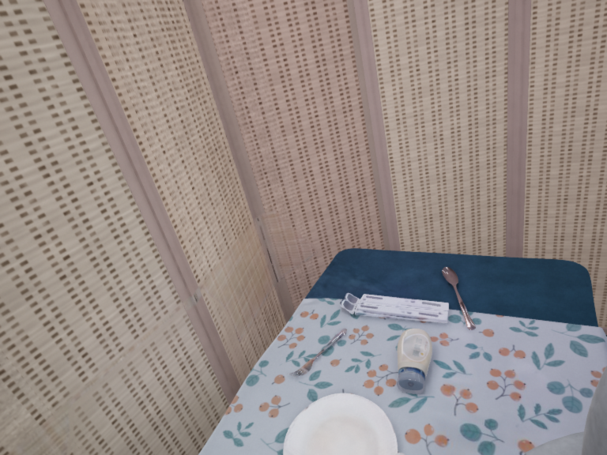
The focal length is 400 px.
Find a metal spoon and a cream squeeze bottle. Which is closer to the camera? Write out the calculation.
Metal spoon: at (450, 276), depth: about 107.6 cm
Cream squeeze bottle: at (412, 351), depth: about 82.1 cm
Compare the depths: 82.1 < 107.6
Closer to the camera: cream squeeze bottle
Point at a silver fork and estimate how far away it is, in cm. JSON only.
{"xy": [342, 332], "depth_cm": 97.5}
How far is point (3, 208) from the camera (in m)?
0.612
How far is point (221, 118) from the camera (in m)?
1.128
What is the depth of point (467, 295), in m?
1.003
